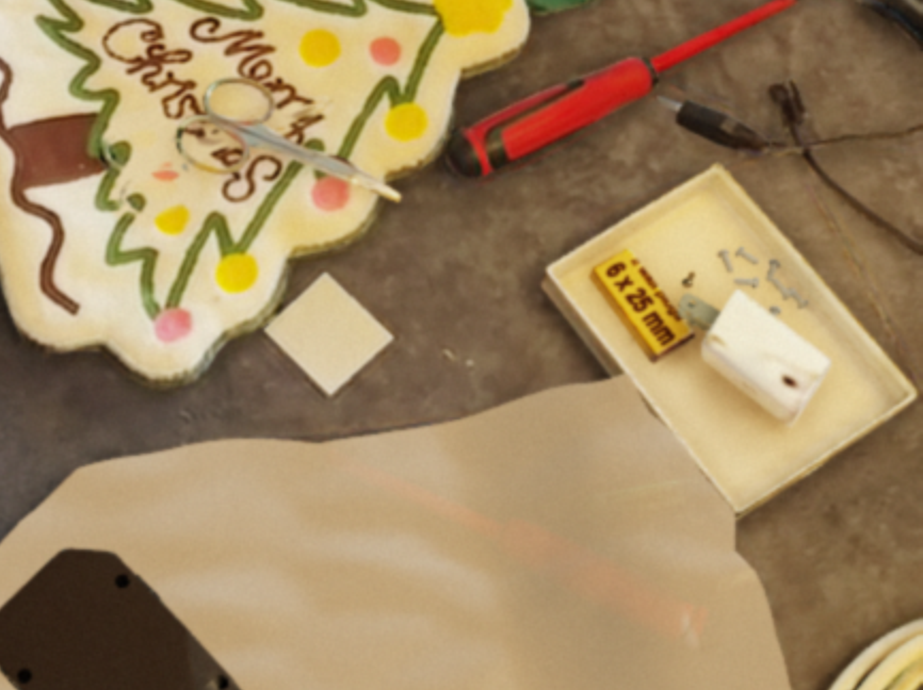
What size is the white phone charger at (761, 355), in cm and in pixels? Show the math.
Actual size: about 5.5 cm
Edges: (684, 295), (811, 394)
Apparent size = sqrt((811 - 684)^2 + (394 - 295)^2) = 161 px
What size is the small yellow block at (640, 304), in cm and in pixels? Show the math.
Actual size: about 4.2 cm
Edges: (606, 259), (675, 351)
Apparent size = sqrt((675 - 606)^2 + (351 - 259)^2) = 115 px
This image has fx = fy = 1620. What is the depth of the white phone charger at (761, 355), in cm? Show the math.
Distance from the camera = focal length * actual size / apparent size = 1620 * 5.5 / 161 = 55.3 cm
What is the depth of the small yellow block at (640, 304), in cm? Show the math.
Distance from the camera = focal length * actual size / apparent size = 1620 * 4.2 / 115 = 59.2 cm
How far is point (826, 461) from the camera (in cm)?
57.2
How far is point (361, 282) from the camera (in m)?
0.610
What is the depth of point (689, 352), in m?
0.593
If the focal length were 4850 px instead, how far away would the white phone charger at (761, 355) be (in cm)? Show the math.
Distance from the camera = focal length * actual size / apparent size = 4850 * 5.5 / 161 = 165.7 cm
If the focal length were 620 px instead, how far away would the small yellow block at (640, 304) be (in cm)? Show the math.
Distance from the camera = focal length * actual size / apparent size = 620 * 4.2 / 115 = 22.6 cm
